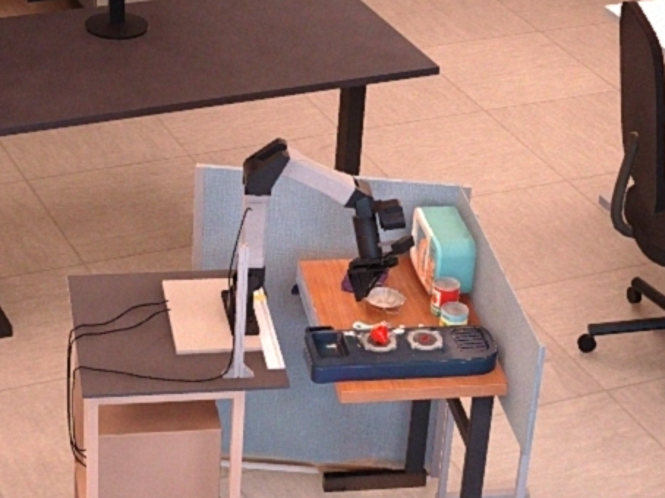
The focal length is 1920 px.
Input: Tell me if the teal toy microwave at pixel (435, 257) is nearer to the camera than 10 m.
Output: Yes
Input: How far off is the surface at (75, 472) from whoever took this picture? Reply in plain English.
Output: The camera depth at the surface at (75, 472) is 4.99 m.
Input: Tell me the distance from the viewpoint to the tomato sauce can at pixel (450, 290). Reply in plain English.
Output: From where the picture was taken, the tomato sauce can at pixel (450, 290) is about 4.64 m away.
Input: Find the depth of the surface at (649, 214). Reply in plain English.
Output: The surface at (649, 214) sits 5.73 m from the camera.
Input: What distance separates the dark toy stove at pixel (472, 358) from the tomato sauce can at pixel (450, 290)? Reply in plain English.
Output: The straight-line distance between the dark toy stove at pixel (472, 358) and the tomato sauce can at pixel (450, 290) is 0.25 m.
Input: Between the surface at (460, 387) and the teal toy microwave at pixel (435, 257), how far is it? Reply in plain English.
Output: The vector from the teal toy microwave at pixel (435, 257) to the surface at (460, 387) has a length of 0.40 m.
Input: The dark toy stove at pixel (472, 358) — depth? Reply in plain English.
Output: The distance from the camera to the dark toy stove at pixel (472, 358) is 4.45 m.
